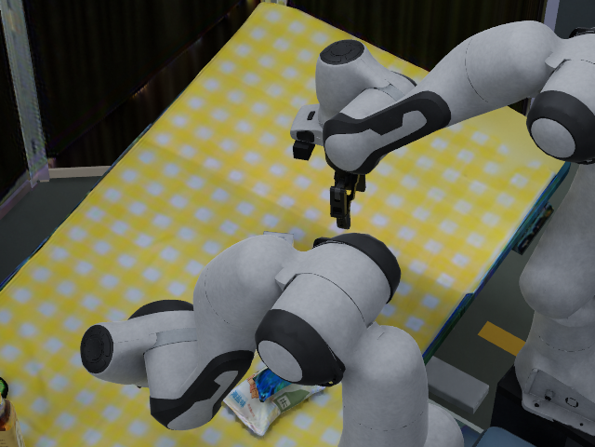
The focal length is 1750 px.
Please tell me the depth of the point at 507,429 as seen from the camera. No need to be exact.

10 ft

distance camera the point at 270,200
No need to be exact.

10 ft

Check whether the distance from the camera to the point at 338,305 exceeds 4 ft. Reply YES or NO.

YES

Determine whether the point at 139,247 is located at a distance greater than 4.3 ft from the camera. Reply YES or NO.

YES

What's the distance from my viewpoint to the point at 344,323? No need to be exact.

7 ft

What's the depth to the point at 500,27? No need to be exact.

8 ft

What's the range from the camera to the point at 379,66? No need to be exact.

9 ft

